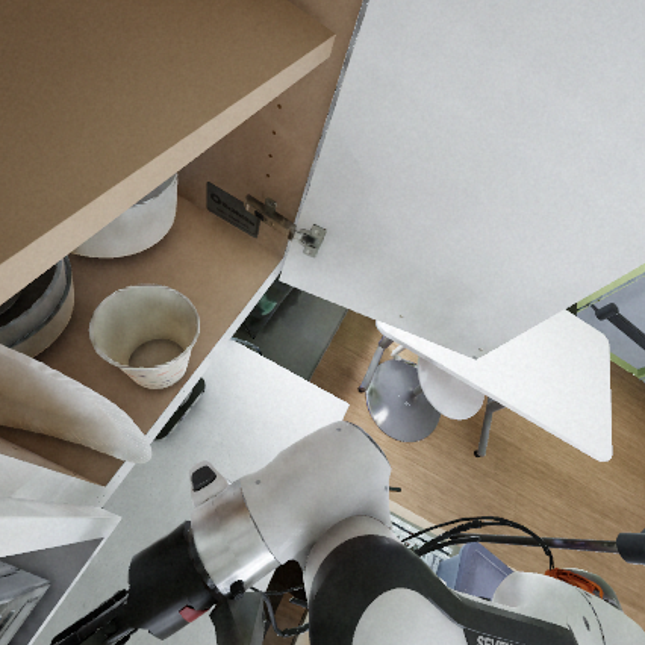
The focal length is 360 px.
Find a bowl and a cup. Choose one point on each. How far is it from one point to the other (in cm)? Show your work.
Bowl: at (58, 321), depth ≈ 37.1 cm
Cup: at (152, 348), depth ≈ 43.1 cm
Offset in the image plane ≈ 6.7 cm
Depth offset = 43.1 − 37.1 = 6.0 cm
Total distance = √(offset in the image plane² + depth offset²) = √(6.7² + 6.0²) = 9.0 cm
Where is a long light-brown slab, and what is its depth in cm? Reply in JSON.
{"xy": [3, 379], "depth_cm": 29.2}
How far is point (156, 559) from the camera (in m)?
0.303
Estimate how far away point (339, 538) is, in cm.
31.6
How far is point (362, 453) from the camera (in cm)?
35.4
